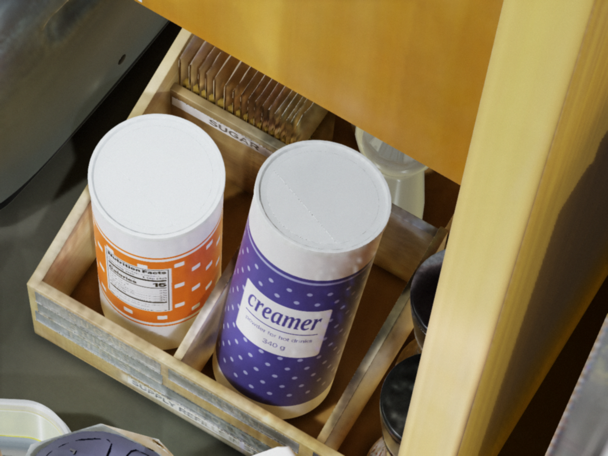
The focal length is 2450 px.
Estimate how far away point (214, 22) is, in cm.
107.3
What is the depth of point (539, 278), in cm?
73.0
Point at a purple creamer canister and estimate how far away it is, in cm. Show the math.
Position in the image: (285, 244)
Endpoints: (237, 256), (360, 298)
Apparent span = sqrt((360 - 237)^2 + (298 - 256)^2) = 130 px
Physical span ≈ 7.5 cm
Depth = focal length * physical span / apparent span = 2450 * 7.5 / 130 = 141.3 cm
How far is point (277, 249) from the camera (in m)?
1.36
